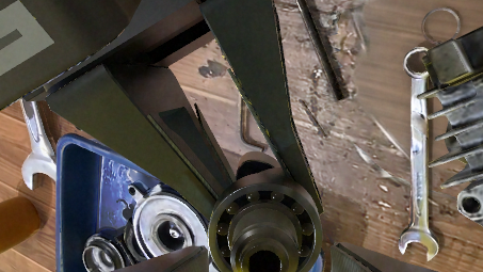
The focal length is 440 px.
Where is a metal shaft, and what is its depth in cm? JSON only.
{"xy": [258, 251], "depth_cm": 12.0}
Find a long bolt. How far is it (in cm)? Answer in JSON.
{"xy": [327, 66], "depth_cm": 32.6}
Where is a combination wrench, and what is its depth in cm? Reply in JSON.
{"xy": [420, 109], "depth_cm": 30.8}
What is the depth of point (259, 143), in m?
0.376
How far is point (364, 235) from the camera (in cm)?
35.8
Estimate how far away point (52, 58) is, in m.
0.064
